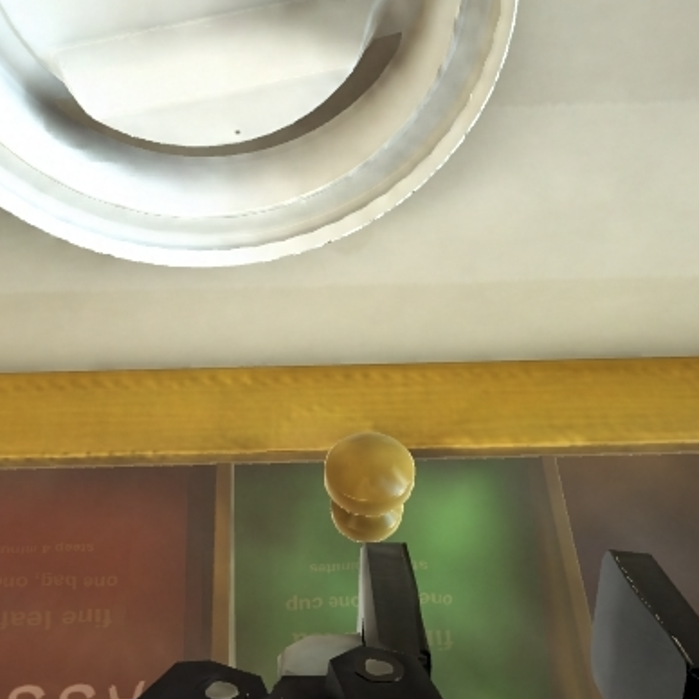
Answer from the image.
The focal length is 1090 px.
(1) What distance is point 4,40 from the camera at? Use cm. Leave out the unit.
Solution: 17.7
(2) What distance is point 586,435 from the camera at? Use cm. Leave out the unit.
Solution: 22.5
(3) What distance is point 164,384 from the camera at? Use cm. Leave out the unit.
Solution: 23.1
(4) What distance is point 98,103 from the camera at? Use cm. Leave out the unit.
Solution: 17.7
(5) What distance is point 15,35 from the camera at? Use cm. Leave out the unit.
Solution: 17.6
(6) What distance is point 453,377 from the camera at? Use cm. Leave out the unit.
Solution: 23.5
